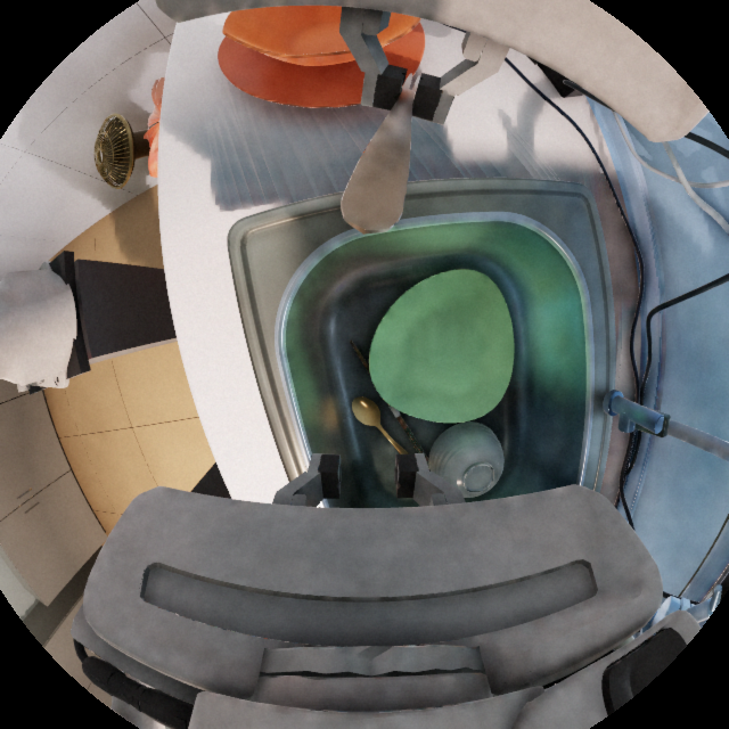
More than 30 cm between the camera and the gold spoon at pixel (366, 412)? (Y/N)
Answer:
Y
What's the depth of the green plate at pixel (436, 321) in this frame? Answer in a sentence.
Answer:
It's about 42.8 cm away.
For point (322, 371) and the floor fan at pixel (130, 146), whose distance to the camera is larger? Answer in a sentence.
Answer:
The floor fan at pixel (130, 146) is more distant.
